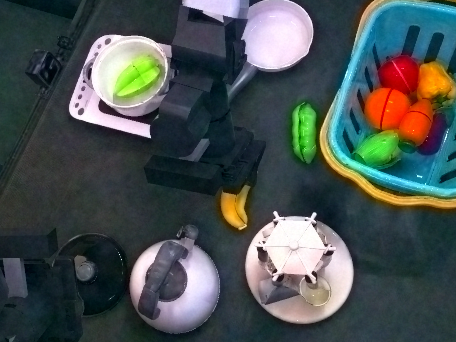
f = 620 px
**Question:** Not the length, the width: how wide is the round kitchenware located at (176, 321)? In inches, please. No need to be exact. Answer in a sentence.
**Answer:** In reality, the round kitchenware located at (176, 321) is 5in wide.

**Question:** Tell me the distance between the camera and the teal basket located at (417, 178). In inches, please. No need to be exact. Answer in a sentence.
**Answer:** The photo places the teal basket located at (417, 178) at a depth of 33in.

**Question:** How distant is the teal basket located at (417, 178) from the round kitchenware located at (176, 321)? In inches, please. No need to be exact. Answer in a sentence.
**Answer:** The teal basket located at (417, 178) lies at a distance from the round kitchenware located at (176, 321) of about 15in.

